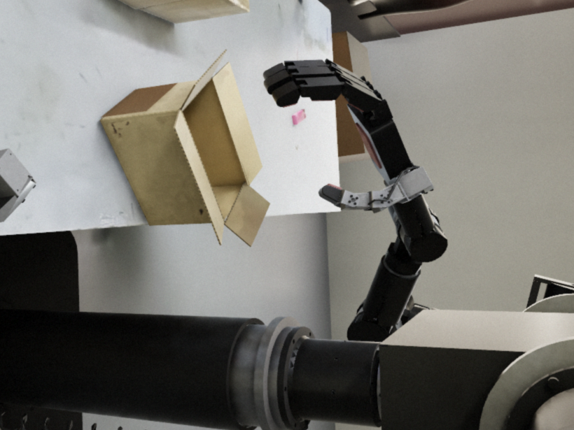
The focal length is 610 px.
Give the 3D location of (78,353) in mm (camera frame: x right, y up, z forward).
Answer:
(-329, -219, 947)

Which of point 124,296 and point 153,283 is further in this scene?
point 153,283

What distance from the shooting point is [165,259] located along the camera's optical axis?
2.408 metres

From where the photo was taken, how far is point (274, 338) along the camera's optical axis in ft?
2.802

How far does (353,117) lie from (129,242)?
4.778 ft

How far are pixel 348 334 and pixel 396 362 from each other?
22.88 inches

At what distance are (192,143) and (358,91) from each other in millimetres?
234

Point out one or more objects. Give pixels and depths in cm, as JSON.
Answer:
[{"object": "brown cardboard box", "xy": [158, 147], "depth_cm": 85.0}]

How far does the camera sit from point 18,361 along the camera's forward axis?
0.988 meters

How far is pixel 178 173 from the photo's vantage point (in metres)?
0.868

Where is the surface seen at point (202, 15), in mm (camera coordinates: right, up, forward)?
(-140, 330, 1006)

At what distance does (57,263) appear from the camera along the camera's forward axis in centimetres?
132.1

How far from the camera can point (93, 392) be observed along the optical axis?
933 millimetres

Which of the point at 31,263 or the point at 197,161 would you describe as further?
the point at 31,263

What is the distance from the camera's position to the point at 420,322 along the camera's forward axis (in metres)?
0.839

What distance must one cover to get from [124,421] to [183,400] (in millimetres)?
1411

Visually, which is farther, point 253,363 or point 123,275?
point 123,275

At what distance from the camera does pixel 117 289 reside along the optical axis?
2122 millimetres
